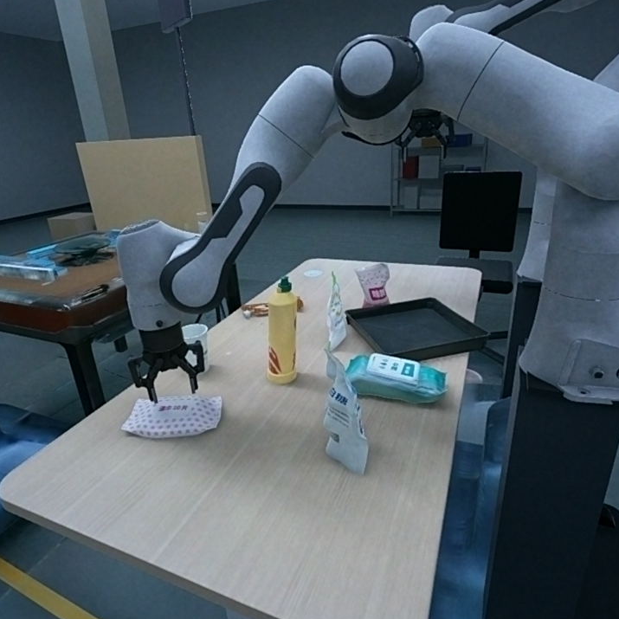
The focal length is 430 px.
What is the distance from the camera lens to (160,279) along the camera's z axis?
2.135ft

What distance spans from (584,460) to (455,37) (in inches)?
25.37

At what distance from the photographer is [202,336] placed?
982 millimetres

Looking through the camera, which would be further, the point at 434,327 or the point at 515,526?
the point at 434,327

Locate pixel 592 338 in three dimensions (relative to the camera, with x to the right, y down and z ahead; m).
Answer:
(0.397, 0.041, 0.614)

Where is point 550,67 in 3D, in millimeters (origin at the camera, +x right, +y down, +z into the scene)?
(306, -308, 552)

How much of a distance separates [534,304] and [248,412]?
0.759m

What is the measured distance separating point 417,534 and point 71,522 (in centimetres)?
49.9

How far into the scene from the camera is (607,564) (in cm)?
124.0

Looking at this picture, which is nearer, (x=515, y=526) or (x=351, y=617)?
(x=351, y=617)

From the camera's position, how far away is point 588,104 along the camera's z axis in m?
0.512

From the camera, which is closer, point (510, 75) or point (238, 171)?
point (510, 75)

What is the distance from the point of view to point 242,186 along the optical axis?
2.052ft

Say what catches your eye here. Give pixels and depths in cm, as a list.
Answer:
- teal wet wipes pack (400, 383): 86.2 cm
- yellow bottle (280, 332): 91.5 cm
- black tray (377, 326): 119.5 cm
- office chair (500, 278): 227.6 cm

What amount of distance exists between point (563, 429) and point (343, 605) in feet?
1.371

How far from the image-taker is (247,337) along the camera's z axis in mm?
1185

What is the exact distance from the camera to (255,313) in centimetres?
131.3

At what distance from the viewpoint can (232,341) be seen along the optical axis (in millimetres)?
1165
